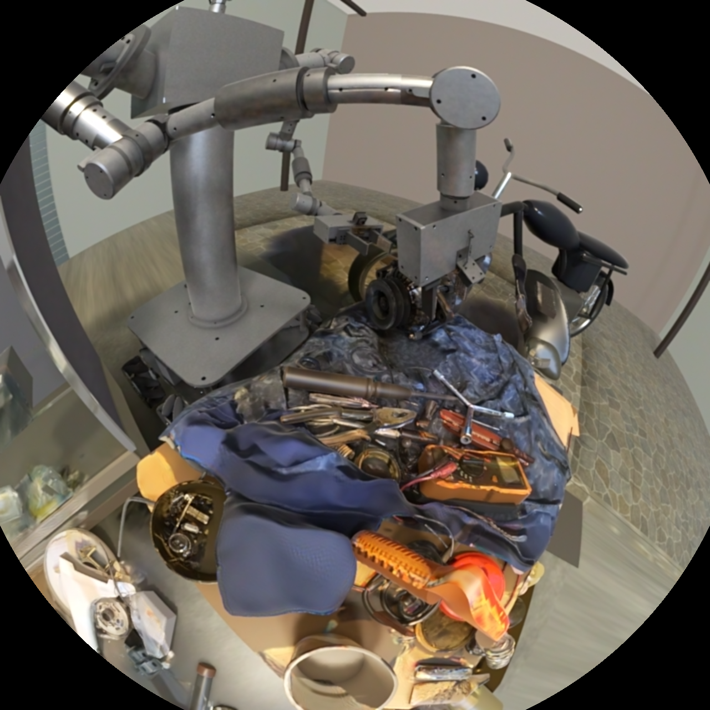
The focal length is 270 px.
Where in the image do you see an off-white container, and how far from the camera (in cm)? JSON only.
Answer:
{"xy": [308, 657], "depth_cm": 15.0}

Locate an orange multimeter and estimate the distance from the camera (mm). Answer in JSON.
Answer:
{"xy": [451, 470], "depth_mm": 270}

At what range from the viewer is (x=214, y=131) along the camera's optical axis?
1.223ft

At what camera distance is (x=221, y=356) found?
0.63 metres

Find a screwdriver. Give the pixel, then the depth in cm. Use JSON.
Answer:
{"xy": [303, 381], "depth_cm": 37.3}

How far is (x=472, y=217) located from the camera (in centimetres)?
27.6

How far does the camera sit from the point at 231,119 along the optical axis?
0.587 ft

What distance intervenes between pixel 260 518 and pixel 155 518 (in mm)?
139

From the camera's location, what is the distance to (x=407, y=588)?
0.14 m

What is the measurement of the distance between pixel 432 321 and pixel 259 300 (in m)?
0.57

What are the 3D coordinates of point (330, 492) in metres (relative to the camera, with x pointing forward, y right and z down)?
(0.246, -0.024, 0.136)

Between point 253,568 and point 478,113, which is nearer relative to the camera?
point 478,113

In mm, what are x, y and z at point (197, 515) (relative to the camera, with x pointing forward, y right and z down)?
(213, -162, 166)

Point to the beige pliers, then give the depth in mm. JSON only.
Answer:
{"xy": [392, 417], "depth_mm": 361}

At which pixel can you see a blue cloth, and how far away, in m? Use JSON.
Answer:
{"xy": [260, 536], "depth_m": 0.169}

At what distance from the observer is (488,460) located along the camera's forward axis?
1.032 feet

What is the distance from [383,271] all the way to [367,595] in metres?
0.55

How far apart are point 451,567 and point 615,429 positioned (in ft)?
6.32

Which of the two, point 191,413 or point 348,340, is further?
point 348,340

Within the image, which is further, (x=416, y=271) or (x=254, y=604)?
(x=416, y=271)

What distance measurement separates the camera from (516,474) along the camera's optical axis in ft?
0.98

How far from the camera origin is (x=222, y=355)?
2.078 feet
